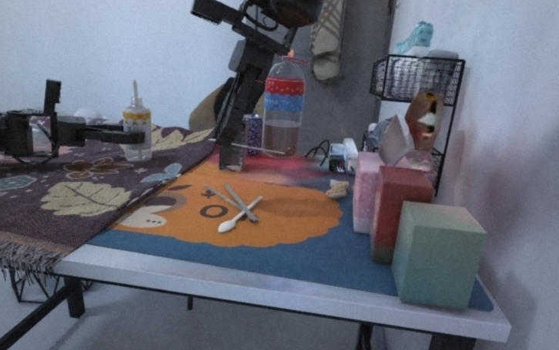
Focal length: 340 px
Query: Which one's nearer, the green box at pixel (421, 250) or pixel (366, 127)?
Result: The green box at pixel (421, 250)
Query: Please tell me whether pixel (299, 24) or the brown rounded ornament at pixel (419, 125) is farther from the camera.
Result: The brown rounded ornament at pixel (419, 125)
Query: what is distance of the pale pointed package at pixel (399, 136) to the camera
Result: Approximately 57.0 cm
